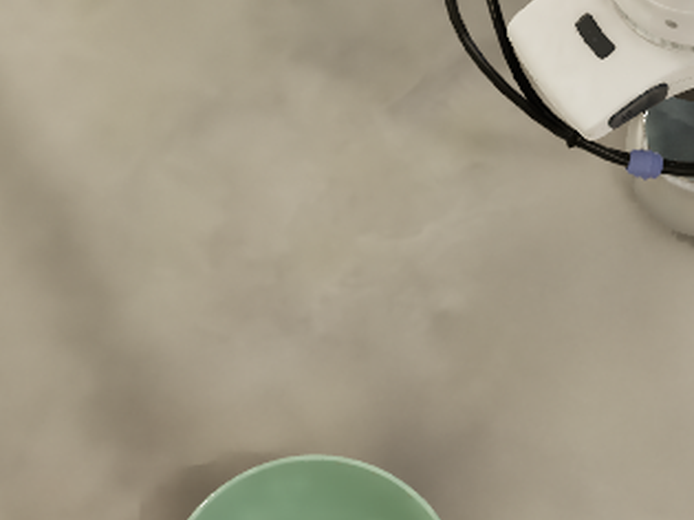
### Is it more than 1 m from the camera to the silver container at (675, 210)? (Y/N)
Y.

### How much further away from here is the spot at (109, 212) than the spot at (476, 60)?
0.27 m.

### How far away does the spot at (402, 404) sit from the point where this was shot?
1.65 m.

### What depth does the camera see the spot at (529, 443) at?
1.64 m.

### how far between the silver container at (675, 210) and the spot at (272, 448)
0.24 m.

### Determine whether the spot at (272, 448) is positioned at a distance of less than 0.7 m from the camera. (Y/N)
N.

